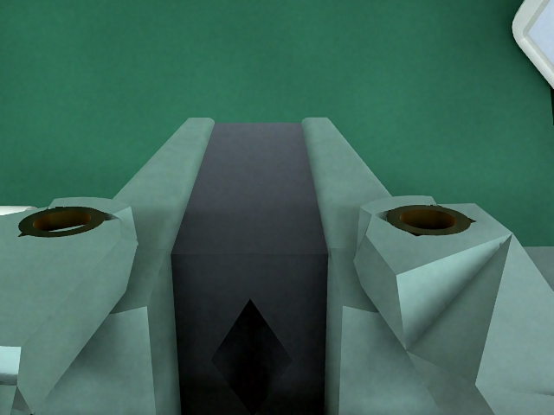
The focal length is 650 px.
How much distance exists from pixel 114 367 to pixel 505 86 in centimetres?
23.8

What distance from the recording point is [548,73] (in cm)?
24.8

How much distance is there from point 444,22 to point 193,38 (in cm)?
10.0

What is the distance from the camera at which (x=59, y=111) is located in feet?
0.810

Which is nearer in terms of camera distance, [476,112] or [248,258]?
[248,258]

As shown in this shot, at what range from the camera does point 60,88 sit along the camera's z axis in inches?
9.83

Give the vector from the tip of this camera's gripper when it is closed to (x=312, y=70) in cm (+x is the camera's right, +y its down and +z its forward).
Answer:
(1.7, -5.1, 15.0)

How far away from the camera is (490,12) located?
0.263m

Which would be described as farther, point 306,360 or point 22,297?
point 306,360

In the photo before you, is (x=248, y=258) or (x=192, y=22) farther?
(x=192, y=22)

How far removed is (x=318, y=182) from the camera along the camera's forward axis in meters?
0.072

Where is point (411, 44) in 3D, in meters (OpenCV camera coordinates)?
(0.053, -0.065, 0.258)

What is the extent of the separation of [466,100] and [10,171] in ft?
0.568

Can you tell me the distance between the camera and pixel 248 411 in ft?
0.201

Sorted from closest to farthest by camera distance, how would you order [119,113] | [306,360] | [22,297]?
[22,297] < [306,360] < [119,113]

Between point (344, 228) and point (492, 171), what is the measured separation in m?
0.199

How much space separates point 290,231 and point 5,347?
32 mm

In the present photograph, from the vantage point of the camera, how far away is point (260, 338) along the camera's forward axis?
2.87 inches

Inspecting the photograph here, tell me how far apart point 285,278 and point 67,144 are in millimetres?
204

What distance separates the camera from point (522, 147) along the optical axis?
0.805 ft

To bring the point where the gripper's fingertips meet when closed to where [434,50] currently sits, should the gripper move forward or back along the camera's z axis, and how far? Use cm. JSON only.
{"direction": "forward", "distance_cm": 15.4}

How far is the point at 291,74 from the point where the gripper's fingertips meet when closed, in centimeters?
15.8

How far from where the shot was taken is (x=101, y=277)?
0.135ft

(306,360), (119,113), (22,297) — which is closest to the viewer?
(22,297)

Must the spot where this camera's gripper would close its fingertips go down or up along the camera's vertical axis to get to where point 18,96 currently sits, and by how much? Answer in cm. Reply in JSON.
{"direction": "up", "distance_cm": 4.0}

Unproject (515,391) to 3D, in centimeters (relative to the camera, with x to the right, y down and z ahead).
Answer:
(1.0, 0.8, 2.8)

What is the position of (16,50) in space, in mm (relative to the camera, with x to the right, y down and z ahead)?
(-101, -61, 254)
